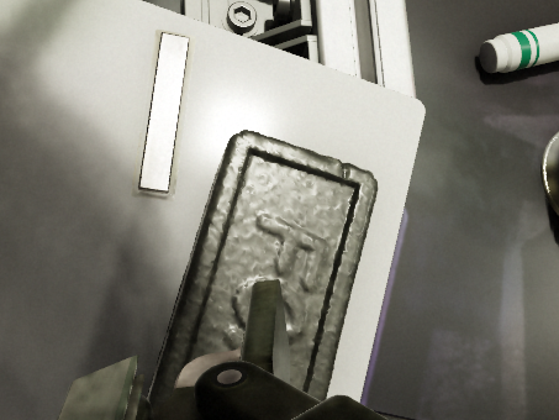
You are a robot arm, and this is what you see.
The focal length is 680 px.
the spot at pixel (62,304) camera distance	21.8 centimetres
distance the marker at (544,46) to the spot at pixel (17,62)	23.9 centimetres
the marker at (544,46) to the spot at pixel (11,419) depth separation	11.7 centimetres
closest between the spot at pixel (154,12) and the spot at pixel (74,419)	the spot at pixel (74,419)
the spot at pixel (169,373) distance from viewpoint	19.2 centimetres
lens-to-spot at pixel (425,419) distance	28.5 centimetres
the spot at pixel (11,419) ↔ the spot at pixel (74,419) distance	12.4 centimetres
